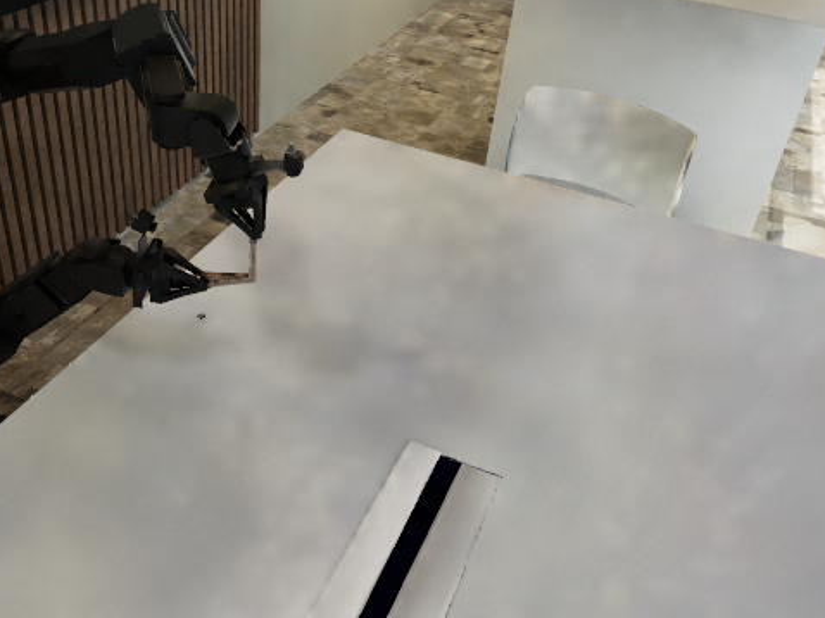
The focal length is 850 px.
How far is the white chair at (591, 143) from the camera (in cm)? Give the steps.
True size ≈ 47.7 cm
Endpoints: (514, 122), (686, 169)
Size in the image = √((686 − 514)² + (169 − 122)²) = 178 px
Distance = focal length × true size ÷ size in the image = 850 × 47.7 ÷ 178 = 227.8 cm
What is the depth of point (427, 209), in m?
1.809
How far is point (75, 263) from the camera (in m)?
1.268
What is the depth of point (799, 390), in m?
1.421
